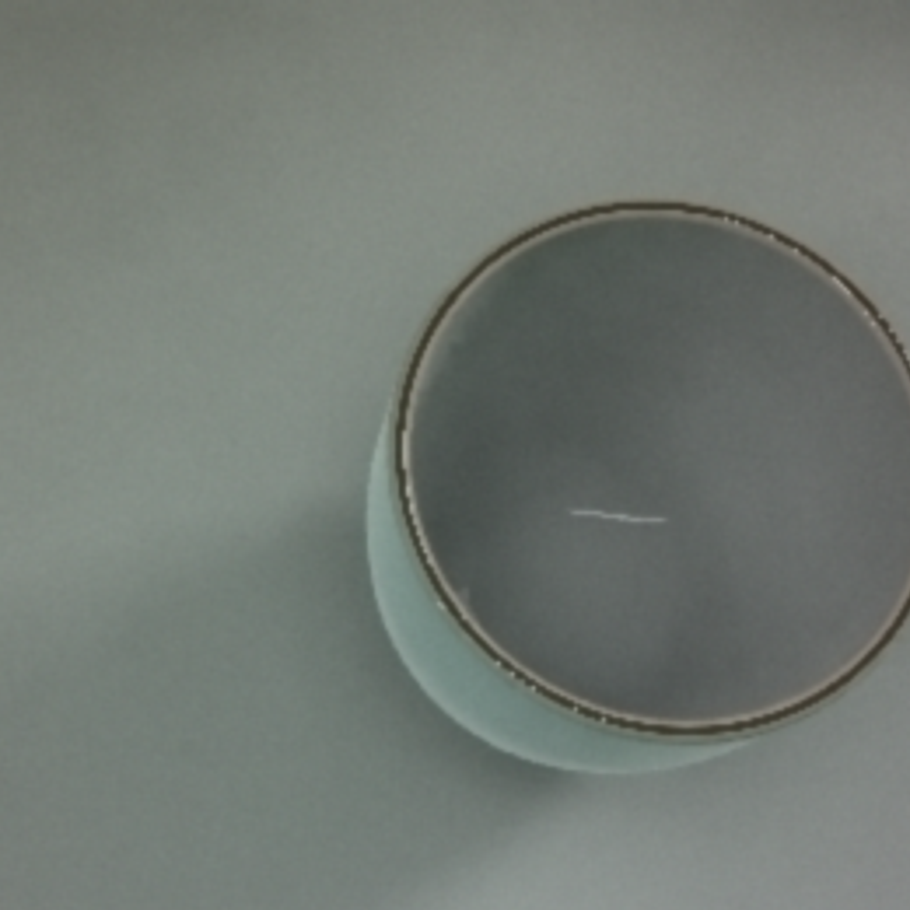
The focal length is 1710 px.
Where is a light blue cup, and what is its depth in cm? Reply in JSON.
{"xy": [747, 425], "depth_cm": 26.3}
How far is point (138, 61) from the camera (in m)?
0.31
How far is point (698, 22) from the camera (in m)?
0.32
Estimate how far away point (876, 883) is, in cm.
28.5
